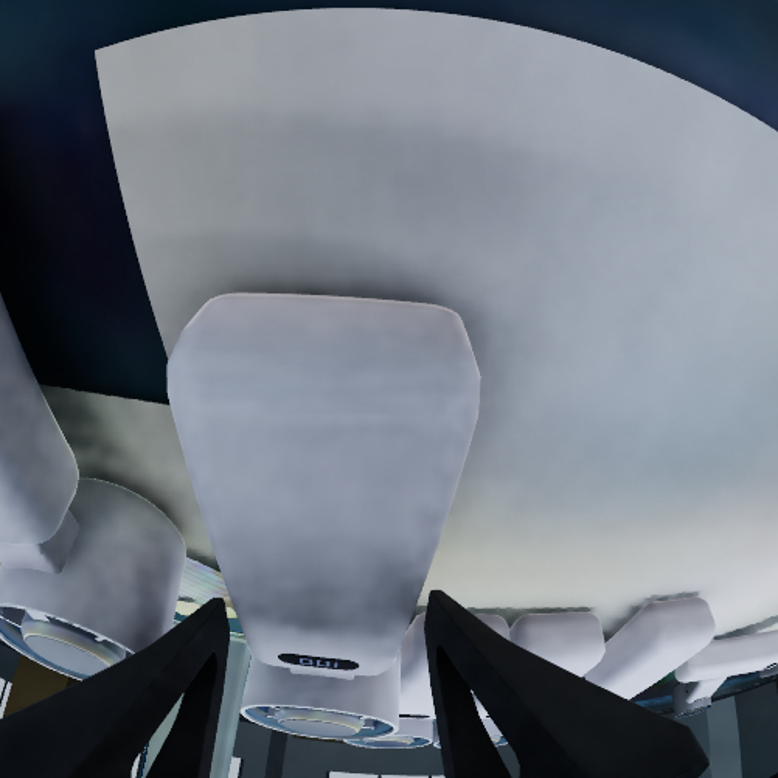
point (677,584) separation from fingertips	0.153 metres.
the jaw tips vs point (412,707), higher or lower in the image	Higher.
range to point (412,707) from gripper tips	0.121 metres.
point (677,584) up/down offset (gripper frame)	Down: 0.027 metres.
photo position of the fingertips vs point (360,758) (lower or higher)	Higher.
